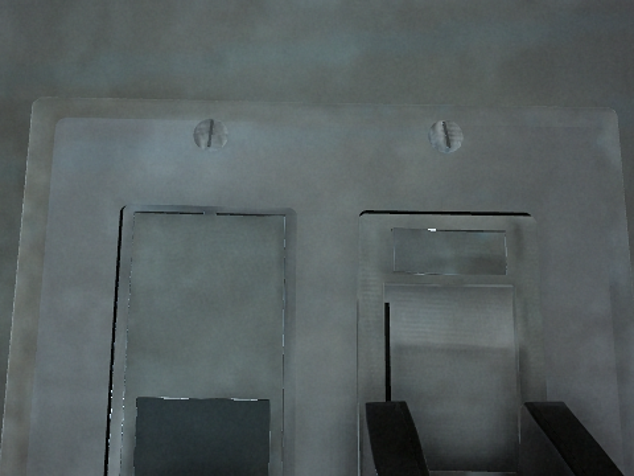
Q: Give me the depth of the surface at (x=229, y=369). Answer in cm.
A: 17.5 centimetres.
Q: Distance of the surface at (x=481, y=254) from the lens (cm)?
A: 18.3 centimetres.
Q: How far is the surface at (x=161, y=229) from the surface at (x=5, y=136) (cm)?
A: 3.9 centimetres.
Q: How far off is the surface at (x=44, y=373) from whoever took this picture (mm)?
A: 174 millimetres.
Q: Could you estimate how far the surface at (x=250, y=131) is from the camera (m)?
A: 0.189 metres.
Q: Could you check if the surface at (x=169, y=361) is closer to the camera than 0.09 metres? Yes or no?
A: No.
